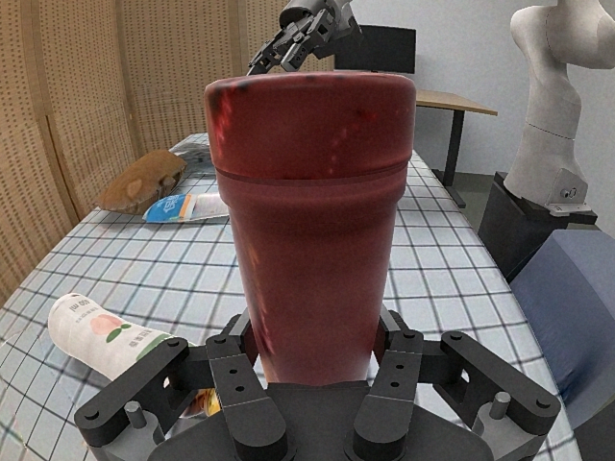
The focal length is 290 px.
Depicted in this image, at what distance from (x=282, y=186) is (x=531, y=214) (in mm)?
538

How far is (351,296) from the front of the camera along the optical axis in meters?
0.085

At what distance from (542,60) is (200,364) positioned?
2.061 feet

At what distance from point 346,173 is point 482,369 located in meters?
0.076

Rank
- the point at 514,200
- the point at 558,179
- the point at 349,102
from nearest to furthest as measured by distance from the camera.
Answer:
the point at 349,102 → the point at 558,179 → the point at 514,200

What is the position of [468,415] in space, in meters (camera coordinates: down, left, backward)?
(0.064, -0.056, -0.075)

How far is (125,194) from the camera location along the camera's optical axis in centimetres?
40.2

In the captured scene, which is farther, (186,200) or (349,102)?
(186,200)

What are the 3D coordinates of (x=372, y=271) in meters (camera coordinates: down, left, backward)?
(0.012, -0.020, -0.085)

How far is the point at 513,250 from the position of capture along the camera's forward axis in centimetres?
47.5

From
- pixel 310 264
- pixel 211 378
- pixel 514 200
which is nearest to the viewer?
pixel 310 264

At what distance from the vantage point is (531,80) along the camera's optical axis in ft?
1.205

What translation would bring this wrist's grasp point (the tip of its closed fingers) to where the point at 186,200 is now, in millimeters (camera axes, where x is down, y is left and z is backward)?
(-95, 190, -271)

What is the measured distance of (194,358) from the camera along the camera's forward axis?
98mm

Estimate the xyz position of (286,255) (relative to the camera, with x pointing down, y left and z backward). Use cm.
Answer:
(0.7, 0.5, -7.6)

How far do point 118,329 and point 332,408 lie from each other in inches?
7.93

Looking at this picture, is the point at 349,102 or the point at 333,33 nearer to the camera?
the point at 349,102

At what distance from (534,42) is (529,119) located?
0.150 m

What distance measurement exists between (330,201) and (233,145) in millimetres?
26

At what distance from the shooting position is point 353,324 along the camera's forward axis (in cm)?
9.3

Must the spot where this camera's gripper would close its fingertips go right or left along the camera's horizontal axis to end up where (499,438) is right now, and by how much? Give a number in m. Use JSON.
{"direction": "right", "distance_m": 0.047}

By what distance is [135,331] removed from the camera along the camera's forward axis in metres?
0.188

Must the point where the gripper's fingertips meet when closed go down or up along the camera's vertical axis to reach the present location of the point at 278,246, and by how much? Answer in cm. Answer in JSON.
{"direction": "up", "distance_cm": 4.4}

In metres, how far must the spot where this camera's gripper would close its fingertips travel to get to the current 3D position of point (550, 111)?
0.529

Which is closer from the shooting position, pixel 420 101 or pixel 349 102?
pixel 349 102

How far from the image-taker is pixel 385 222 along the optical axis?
80 mm

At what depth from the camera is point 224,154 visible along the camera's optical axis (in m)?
0.067
